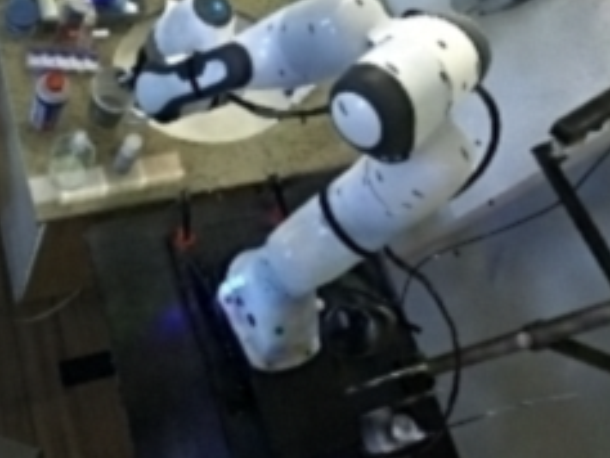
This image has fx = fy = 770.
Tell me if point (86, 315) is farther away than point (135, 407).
yep
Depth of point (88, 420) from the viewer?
2.12 m
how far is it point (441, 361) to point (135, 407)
0.55 m
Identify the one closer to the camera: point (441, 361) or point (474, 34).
point (474, 34)
